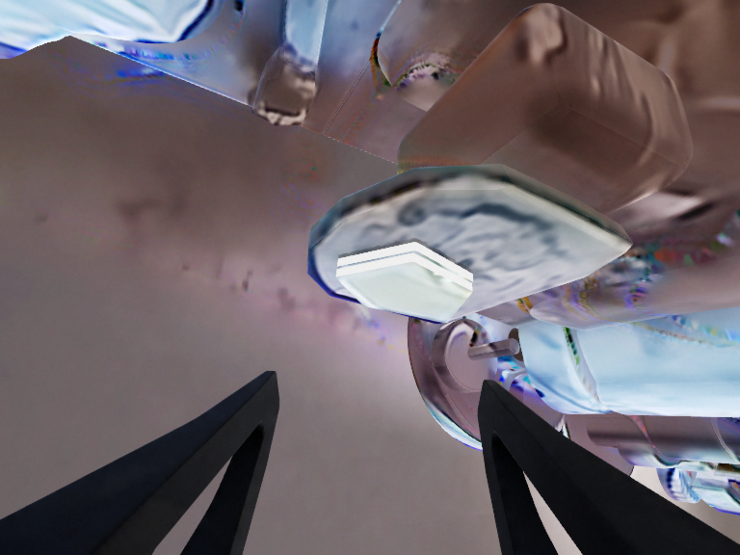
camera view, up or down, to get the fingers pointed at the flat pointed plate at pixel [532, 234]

up

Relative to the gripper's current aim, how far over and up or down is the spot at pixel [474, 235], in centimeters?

right: 2.6; up: 4.5

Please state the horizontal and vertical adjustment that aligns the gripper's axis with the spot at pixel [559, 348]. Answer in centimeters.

right: 8.8; down: 3.1

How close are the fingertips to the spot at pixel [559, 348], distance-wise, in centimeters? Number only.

11.5

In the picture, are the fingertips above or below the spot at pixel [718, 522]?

above

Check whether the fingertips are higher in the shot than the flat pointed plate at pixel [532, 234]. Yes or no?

no

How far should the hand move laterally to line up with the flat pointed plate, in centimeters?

right: 4.2

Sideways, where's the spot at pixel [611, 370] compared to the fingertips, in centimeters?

right: 9.9

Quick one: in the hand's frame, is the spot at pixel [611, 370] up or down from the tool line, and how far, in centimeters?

down: 2.5

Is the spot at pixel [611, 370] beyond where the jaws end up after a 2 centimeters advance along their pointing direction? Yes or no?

yes

